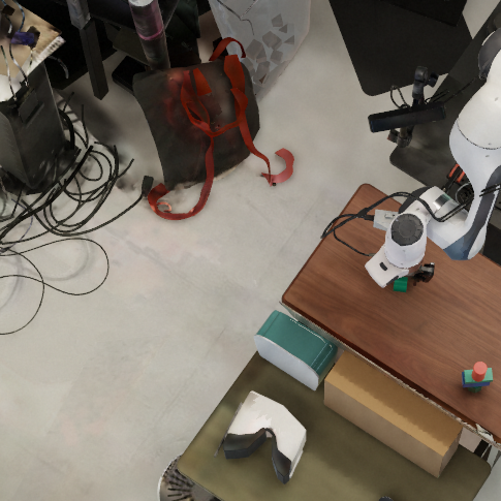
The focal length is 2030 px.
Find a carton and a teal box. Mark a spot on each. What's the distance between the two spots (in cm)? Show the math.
Carton: at (428, 436), depth ≈ 441.0 cm
Teal box: at (294, 357), depth ≈ 449.7 cm
Offset across the image ≈ 33.6 cm
Depth offset = 449.7 - 441.0 = 8.7 cm
Total distance = √(offset across the image² + depth offset²) = √(33.6² + 8.7²) = 34.7 cm
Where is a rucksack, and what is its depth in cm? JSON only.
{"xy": [210, 107], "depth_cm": 533.1}
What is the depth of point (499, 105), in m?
4.084
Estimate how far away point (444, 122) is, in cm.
478.4
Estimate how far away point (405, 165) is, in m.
4.746
